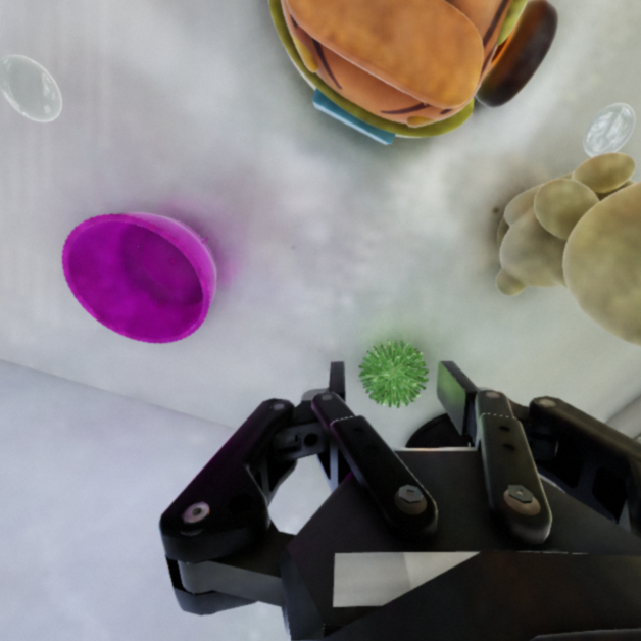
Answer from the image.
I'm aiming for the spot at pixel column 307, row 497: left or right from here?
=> Easy: left.
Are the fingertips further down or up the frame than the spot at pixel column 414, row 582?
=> The fingertips are further up in the frame.
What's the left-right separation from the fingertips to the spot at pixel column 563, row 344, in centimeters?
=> From here, 11.4 centimeters to the right.
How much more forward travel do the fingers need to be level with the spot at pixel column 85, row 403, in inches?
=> Around 0.8 inches to go.
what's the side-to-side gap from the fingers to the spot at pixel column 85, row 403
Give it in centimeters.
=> About 19.0 centimeters to the left.
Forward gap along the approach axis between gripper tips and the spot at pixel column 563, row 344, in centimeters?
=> About 2.5 centimeters.
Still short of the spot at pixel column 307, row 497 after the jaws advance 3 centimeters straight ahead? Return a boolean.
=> False
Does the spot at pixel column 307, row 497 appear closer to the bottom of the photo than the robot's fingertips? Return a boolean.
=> True.
